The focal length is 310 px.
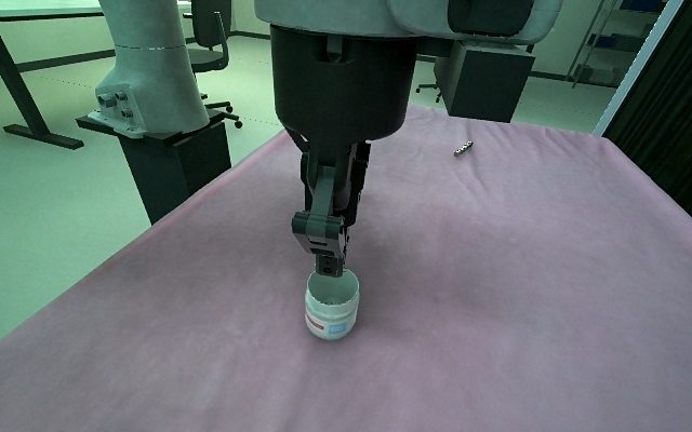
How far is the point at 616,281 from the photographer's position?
366 mm

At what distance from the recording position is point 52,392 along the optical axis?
229 millimetres

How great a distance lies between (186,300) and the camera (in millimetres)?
301

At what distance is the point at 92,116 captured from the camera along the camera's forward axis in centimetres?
59.8

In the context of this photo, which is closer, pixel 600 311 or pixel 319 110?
pixel 319 110

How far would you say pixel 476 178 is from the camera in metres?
0.55

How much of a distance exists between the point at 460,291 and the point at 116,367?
32.1 centimetres

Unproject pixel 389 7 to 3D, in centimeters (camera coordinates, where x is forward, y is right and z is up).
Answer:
(11.6, 1.6, 7.8)

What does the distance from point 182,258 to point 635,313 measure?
1.610 ft

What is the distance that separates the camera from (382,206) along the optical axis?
454mm

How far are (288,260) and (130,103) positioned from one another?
1.458ft

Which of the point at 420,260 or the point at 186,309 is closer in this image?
the point at 186,309

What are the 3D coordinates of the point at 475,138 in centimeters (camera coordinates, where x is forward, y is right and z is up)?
(69.7, 28.9, 17.3)

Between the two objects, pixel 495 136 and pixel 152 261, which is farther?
pixel 495 136

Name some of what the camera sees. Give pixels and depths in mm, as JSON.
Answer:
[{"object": "white jar", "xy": [338, 294], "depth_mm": 310}]

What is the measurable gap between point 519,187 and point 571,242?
14.1 centimetres

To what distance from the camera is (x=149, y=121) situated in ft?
1.81

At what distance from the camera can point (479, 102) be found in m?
0.13
